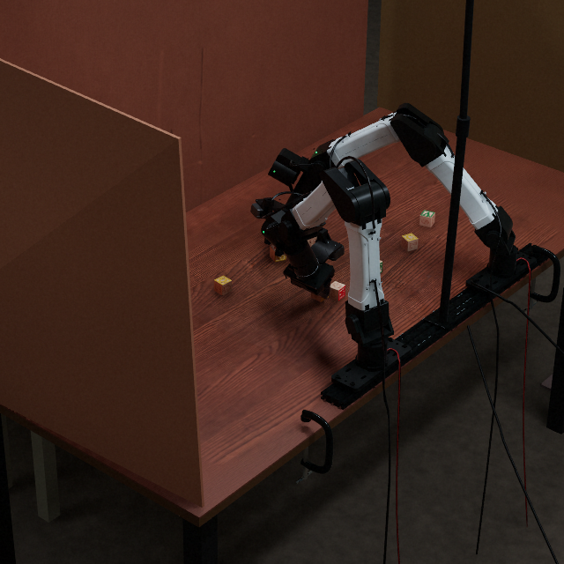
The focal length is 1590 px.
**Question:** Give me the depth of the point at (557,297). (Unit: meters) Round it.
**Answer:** 5.0 m

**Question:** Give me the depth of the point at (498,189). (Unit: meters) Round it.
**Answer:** 4.1 m

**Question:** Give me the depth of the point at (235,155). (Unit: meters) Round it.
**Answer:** 4.0 m

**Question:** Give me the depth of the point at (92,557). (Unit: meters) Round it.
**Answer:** 4.0 m

